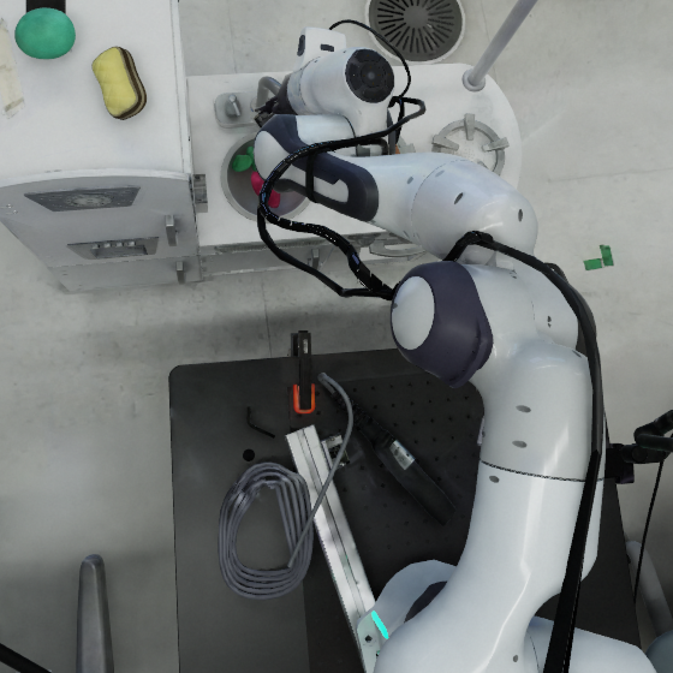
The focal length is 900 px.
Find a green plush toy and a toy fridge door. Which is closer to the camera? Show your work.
Green plush toy: pixel (35, 27), depth ~ 108.9 cm
Toy fridge door: pixel (59, 212), depth ~ 120.2 cm
Depths: 108.9 < 120.2
Closer to the camera: green plush toy
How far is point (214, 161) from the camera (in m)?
1.538
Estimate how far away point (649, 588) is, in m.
1.790
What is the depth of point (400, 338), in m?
0.847
